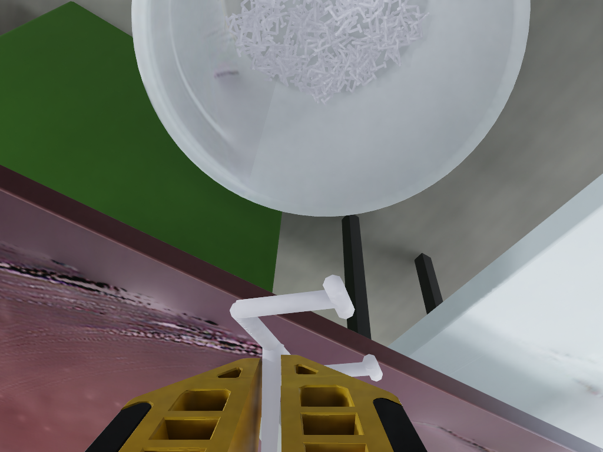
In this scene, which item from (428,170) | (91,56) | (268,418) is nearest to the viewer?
(268,418)

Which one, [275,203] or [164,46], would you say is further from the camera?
[275,203]

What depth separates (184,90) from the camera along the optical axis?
61.1 cm

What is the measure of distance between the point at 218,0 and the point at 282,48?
12.8 centimetres

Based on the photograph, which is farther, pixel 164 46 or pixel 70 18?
pixel 70 18

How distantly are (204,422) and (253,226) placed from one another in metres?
0.57

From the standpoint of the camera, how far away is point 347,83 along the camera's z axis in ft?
2.77

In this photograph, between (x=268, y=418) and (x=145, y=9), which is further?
(x=145, y=9)

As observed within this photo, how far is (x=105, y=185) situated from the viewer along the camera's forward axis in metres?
0.55

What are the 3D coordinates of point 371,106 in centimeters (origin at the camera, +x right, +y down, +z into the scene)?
(12.2, -21.0, 81.7)

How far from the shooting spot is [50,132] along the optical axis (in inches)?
22.18

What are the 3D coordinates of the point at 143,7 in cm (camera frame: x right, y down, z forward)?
(-16.6, -23.0, 49.1)

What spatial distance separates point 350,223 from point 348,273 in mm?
155

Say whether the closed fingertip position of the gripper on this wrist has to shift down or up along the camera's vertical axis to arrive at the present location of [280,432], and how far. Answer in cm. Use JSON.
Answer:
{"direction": "down", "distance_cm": 6.2}

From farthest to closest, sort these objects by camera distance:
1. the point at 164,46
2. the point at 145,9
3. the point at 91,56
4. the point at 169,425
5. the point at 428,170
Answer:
the point at 91,56, the point at 428,170, the point at 164,46, the point at 145,9, the point at 169,425

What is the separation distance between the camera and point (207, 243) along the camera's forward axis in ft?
1.91

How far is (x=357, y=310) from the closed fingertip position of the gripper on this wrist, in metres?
0.72

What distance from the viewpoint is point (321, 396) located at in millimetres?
108

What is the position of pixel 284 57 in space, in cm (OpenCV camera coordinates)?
(-2.8, -28.4, 78.9)

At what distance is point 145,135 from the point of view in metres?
0.67

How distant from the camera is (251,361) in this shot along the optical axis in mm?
122

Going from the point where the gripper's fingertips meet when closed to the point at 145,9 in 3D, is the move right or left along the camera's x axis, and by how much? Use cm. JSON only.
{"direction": "left", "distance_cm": 15.7}

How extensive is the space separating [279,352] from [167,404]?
3.6cm

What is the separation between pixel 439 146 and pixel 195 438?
0.58 m

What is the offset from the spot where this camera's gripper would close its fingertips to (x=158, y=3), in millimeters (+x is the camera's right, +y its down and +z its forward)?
(-152, -291, 392)

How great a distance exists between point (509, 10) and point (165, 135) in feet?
1.56

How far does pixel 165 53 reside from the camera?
56.6 cm
